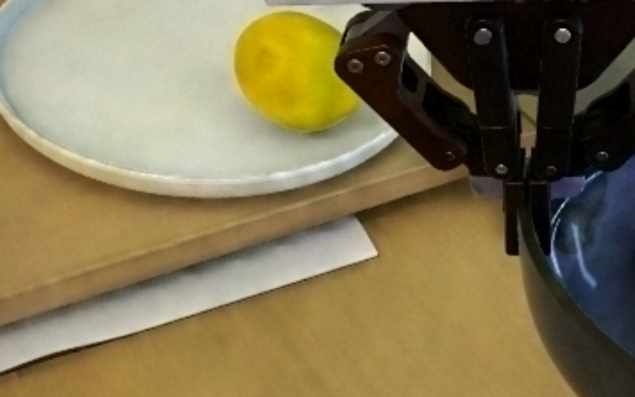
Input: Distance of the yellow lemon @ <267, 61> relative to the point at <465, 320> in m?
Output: 0.172
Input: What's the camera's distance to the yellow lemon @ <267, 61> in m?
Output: 0.567
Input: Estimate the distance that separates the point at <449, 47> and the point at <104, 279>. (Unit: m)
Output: 0.252
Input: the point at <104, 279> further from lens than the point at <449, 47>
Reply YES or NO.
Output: YES
